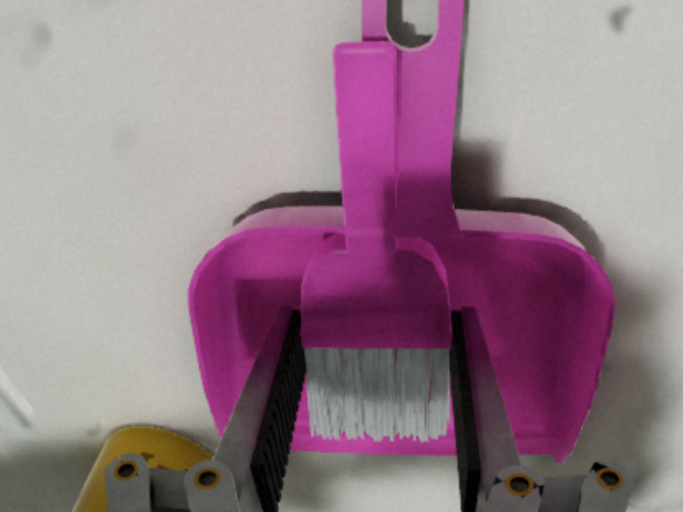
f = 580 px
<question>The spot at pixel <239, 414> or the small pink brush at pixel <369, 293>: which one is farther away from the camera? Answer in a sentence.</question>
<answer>Ranking the spot at pixel <239, 414> and the small pink brush at pixel <369, 293> by depth, the farther comes out as the small pink brush at pixel <369, 293>.</answer>
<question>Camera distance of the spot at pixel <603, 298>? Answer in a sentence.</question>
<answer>The camera depth at the spot at pixel <603, 298> is 6.1 in.</answer>
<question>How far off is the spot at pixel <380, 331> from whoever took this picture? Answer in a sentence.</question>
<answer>The distance between the lens and the spot at pixel <380, 331> is 6.6 in.</answer>
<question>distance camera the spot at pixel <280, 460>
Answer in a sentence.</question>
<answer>The camera depth at the spot at pixel <280, 460> is 5.5 in.</answer>
